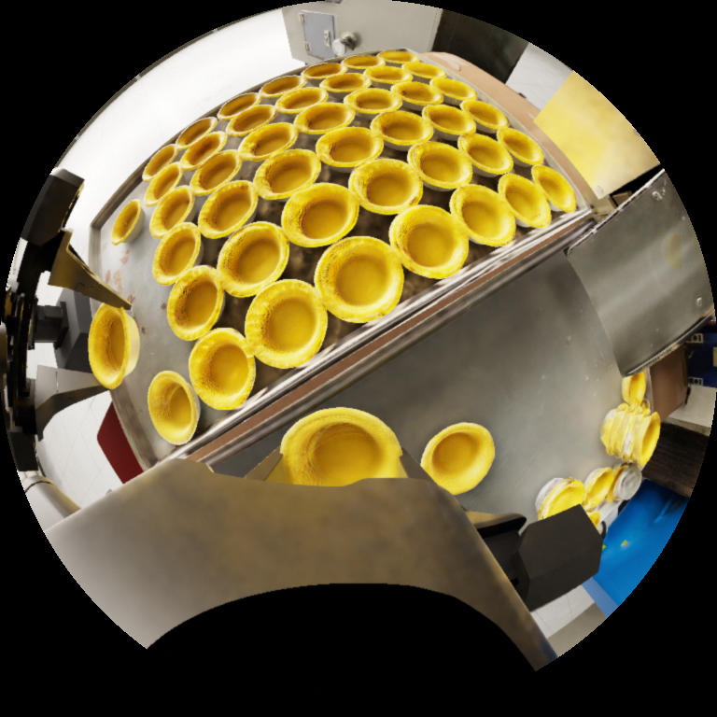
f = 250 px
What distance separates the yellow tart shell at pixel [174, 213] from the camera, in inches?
7.4 inches
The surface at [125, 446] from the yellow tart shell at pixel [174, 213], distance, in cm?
41.2 centimetres
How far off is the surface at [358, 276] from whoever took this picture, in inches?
7.2 inches
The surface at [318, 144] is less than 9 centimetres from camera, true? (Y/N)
N
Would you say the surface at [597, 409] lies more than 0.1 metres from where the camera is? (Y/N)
Y
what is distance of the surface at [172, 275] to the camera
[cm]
18.1 centimetres
